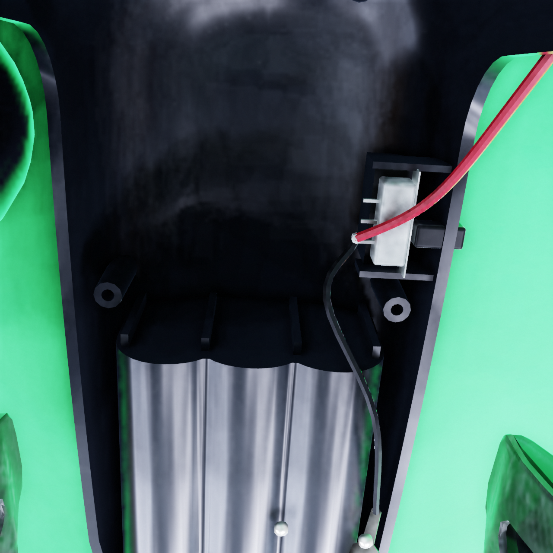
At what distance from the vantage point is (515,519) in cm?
8.5

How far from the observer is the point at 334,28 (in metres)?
0.101

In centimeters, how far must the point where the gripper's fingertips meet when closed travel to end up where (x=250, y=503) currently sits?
1.4

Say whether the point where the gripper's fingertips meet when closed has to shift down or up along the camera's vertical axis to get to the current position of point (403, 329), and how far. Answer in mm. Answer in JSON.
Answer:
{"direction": "up", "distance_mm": 19}

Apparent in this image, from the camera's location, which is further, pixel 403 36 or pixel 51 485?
pixel 51 485

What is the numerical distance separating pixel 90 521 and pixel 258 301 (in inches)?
1.94

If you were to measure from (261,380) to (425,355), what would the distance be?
27 mm

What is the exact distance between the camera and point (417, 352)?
4.12 inches

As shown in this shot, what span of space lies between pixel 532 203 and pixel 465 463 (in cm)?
5.8

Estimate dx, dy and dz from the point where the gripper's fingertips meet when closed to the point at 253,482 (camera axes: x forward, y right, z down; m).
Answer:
(0.008, 0.000, 0.006)

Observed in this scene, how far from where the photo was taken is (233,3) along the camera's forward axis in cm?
9.9

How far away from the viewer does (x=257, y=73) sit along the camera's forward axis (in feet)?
0.342

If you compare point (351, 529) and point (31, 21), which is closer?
point (31, 21)

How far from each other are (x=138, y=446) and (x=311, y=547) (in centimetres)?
3.5

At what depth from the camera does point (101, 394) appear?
11.2 centimetres

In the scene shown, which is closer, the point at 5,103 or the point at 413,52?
the point at 5,103

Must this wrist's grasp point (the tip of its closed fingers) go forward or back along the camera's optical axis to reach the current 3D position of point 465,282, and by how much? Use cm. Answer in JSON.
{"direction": "forward", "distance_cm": 2.5}

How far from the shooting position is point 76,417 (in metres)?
0.106

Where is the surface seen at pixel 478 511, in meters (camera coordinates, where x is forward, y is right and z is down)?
(0.142, 0.045, 0.052)

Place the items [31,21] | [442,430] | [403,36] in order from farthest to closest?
[442,430]
[403,36]
[31,21]

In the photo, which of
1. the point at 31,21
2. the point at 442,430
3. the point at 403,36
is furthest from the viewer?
the point at 442,430

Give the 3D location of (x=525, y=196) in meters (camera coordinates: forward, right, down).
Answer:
(0.115, 0.045, -0.014)

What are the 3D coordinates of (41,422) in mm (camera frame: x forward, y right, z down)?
(132, -49, 30)

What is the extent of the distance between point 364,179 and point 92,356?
54mm

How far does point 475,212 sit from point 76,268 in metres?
0.070

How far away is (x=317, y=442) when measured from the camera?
0.333ft

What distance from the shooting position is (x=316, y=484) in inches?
4.12
